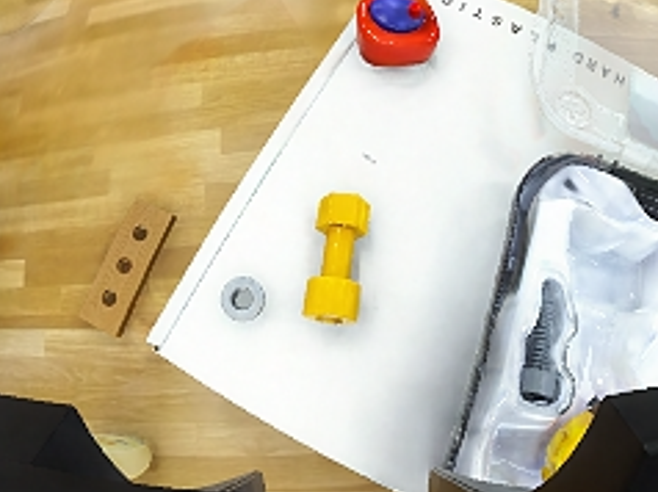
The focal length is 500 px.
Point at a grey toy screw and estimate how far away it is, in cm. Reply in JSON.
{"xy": [540, 377], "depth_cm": 19.5}
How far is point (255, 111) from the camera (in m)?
0.436
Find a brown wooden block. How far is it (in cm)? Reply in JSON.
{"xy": [109, 272], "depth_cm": 38.3}
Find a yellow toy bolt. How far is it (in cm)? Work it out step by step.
Location: (352, 214)
Edges: (329, 323), (345, 193)
Size in pixels = √((345 - 329)² + (323 - 193)²) = 131 px
True size ≈ 6.8 cm
Distance from the camera = focal length · true size / size in pixels = 500 · 6.8 / 131 = 26.0 cm
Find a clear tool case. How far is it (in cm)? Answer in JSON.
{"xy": [620, 17], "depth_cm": 33.1}
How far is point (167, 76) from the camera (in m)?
0.455
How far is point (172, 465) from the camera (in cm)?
34.3
